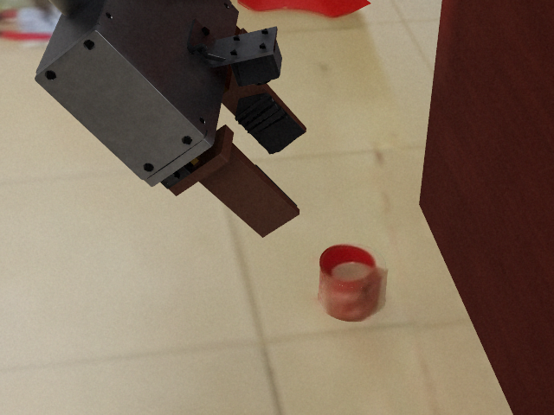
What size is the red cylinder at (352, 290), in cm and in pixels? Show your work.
True size ≈ 11.3 cm
Edges: (351, 321), (355, 241)
Apparent size = √((355 - 351)² + (321 - 241)²) = 80 px
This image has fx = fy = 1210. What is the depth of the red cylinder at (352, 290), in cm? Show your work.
Depth = focal length × true size / apparent size = 1210 × 11.3 / 80 = 170.9 cm
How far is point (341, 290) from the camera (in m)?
1.606
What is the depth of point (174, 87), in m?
0.599
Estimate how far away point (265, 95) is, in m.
0.708
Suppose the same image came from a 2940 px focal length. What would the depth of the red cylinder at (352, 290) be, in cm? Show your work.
Depth = focal length × true size / apparent size = 2940 × 11.3 / 80 = 415.3 cm
